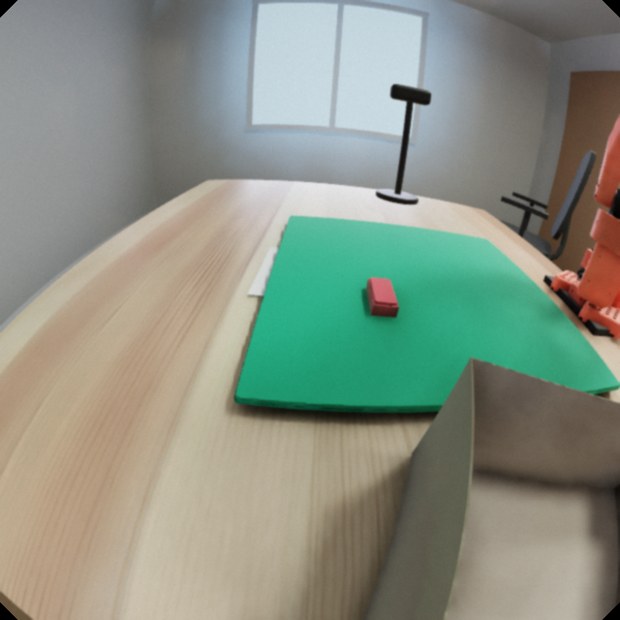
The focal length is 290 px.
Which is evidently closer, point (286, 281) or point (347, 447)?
point (347, 447)

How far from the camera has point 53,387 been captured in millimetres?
115

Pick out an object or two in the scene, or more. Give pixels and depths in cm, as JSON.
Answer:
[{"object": "red toy brick", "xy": [381, 300], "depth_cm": 16.8}]

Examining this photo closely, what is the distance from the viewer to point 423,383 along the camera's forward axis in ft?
0.423

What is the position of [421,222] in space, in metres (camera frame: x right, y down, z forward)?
(0.158, -0.124, 0.382)

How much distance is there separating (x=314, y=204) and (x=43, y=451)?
41.1cm

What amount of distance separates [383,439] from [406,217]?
353mm

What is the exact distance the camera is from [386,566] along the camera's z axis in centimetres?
6.6

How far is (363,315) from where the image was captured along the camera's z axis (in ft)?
0.562

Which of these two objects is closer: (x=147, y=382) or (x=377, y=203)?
(x=147, y=382)

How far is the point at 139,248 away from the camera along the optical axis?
26.2 cm

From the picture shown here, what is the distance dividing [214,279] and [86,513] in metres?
0.179

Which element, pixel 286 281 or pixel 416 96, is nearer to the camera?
pixel 286 281

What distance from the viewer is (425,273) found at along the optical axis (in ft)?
0.733

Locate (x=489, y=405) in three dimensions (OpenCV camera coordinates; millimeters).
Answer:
(58, 31, 79)

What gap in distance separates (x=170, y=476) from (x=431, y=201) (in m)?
0.582

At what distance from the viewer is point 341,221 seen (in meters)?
0.317

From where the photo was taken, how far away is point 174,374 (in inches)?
5.38
